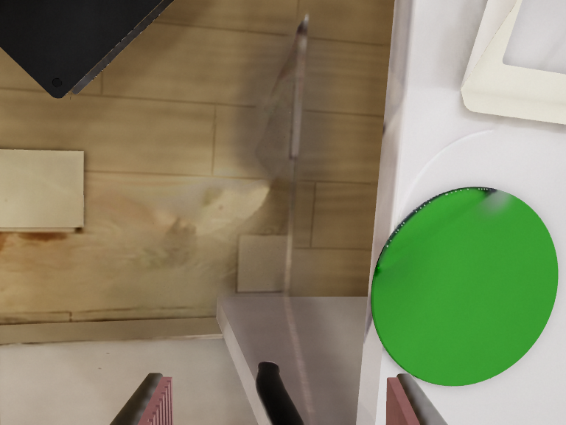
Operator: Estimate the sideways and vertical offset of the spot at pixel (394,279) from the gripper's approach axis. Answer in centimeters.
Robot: Move the gripper 8.3 cm right and 2.6 cm down.
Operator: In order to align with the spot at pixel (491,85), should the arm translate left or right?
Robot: Right!
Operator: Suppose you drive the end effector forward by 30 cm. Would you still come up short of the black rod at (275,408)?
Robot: yep
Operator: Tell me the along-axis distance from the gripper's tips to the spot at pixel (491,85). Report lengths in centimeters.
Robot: Something like 28.2 cm.
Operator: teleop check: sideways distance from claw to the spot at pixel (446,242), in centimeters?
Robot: From here, 12.3 cm right.
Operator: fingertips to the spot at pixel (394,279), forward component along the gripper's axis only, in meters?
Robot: 0.272 m from the fingertips.
